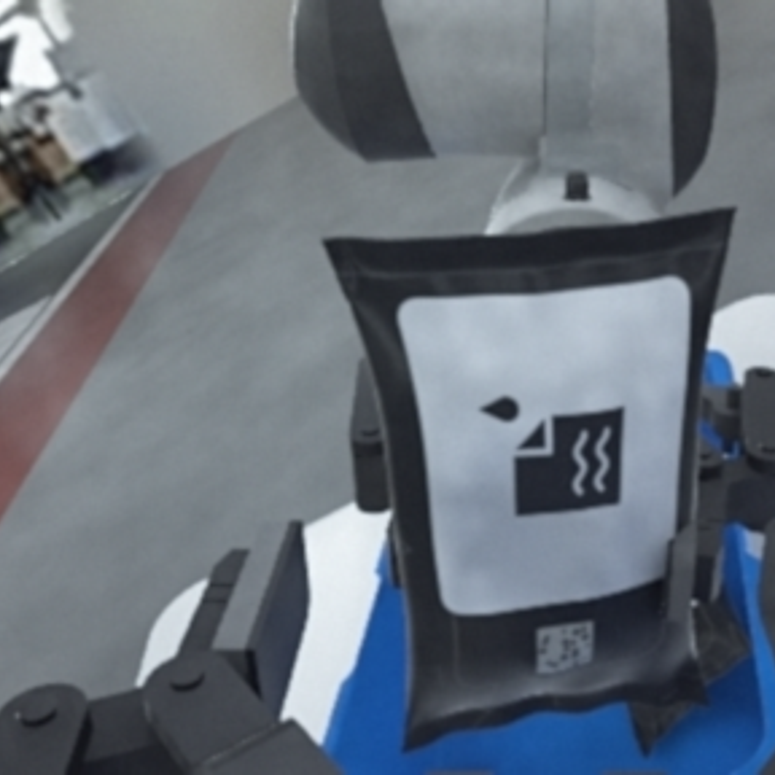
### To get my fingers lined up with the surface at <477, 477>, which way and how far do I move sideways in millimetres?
Left: 11 millimetres.

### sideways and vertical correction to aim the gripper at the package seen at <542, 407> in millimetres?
Right: 2 millimetres / up: 17 millimetres.

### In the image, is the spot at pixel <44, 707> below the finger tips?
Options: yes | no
yes

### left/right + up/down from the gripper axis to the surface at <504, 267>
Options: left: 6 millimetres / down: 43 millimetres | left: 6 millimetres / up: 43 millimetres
left: 6 millimetres / up: 43 millimetres

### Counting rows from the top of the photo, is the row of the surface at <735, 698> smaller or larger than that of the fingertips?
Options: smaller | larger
larger

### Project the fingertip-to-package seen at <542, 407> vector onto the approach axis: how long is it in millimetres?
24 millimetres.

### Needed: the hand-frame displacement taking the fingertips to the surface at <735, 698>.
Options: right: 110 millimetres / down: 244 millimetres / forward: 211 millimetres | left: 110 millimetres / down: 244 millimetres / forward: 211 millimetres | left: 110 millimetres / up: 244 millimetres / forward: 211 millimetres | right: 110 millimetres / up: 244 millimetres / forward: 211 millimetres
right: 110 millimetres / down: 244 millimetres / forward: 211 millimetres

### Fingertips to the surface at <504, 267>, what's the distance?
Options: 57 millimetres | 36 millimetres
57 millimetres

